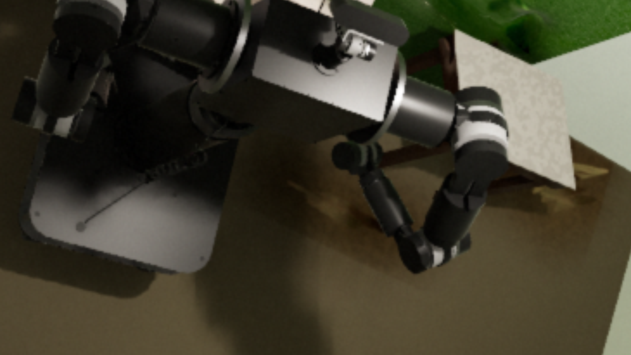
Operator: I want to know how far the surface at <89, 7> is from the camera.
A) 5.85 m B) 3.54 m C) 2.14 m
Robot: C)
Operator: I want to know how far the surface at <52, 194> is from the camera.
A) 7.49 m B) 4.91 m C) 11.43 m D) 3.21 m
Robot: D)
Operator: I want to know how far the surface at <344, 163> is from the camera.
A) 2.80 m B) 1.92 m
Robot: A)
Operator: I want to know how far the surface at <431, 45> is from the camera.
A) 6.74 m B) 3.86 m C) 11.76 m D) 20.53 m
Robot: B)
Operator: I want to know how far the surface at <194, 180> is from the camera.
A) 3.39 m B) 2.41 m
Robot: A)
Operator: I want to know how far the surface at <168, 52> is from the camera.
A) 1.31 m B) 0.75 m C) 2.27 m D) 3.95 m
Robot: C)
